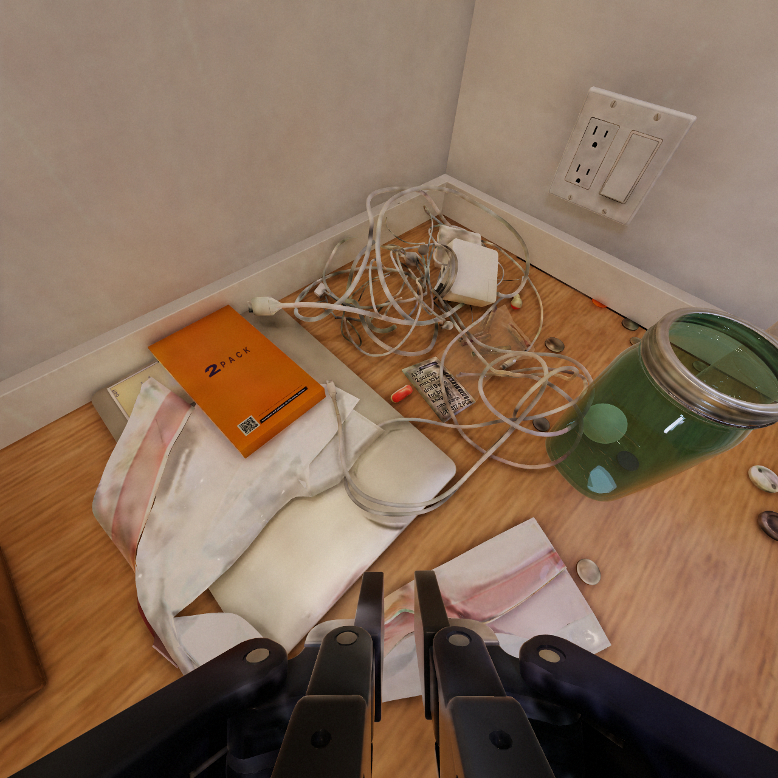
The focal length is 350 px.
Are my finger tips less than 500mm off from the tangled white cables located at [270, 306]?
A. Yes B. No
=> A.
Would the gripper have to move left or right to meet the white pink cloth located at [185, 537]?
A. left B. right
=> A.
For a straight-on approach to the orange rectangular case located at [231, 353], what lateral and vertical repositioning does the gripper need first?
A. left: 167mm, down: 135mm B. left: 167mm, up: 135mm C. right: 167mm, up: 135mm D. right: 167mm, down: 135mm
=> B.
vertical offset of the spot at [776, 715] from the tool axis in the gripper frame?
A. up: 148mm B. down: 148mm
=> B.
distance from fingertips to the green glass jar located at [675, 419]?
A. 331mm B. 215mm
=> B.
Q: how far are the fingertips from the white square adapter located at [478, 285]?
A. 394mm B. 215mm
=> A.
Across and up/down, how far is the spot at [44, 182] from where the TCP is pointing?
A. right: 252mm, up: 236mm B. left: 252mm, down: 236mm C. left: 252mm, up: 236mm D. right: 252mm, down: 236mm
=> C.
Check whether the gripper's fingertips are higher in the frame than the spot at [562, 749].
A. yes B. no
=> A.
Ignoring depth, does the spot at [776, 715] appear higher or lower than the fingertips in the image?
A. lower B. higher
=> A.
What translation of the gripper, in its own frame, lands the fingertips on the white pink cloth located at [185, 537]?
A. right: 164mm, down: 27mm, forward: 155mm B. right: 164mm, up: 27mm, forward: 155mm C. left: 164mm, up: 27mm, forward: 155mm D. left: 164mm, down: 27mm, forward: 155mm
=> D.
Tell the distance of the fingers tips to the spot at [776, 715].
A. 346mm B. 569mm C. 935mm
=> A.
